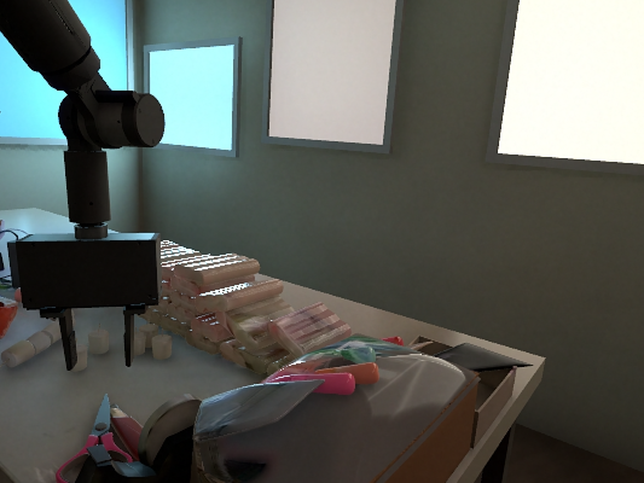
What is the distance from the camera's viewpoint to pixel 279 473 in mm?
460

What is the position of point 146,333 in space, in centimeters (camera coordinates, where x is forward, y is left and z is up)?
(97.4, 35.6, -18.8)

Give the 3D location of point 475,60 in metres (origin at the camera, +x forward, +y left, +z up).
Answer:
(2.025, -0.645, 0.759)

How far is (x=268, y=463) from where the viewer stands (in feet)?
1.546

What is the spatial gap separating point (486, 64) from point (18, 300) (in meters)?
1.868

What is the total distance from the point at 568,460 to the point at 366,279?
1.161m

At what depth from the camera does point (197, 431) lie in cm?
49.5

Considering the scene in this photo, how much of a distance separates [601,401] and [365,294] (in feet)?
3.692

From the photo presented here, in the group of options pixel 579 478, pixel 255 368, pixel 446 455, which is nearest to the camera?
pixel 446 455

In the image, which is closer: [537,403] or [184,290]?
[184,290]

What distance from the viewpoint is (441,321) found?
7.482 feet

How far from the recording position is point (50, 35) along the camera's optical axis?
0.432 metres

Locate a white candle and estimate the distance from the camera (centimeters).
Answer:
(27, 350), 88.4 centimeters

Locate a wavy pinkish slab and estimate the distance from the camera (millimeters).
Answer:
(242,292), 959 millimeters

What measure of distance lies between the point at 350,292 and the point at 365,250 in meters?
0.256

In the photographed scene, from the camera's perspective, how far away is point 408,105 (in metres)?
2.230

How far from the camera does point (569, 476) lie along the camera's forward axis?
5.933 ft

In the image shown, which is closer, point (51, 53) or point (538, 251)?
point (51, 53)

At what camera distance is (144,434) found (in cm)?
53.8
